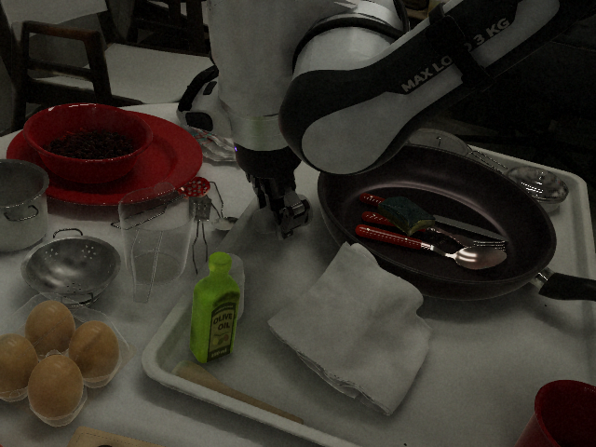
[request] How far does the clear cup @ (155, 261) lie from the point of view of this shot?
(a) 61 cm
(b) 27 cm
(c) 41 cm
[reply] a
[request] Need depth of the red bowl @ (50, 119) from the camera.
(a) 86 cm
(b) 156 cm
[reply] a
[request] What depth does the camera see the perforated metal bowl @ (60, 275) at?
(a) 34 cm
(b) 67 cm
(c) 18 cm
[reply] b
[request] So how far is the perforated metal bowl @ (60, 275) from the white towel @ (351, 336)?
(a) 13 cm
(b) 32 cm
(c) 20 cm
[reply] b
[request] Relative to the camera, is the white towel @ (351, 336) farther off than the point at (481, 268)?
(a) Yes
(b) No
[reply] b
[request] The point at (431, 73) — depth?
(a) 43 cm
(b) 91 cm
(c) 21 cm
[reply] a
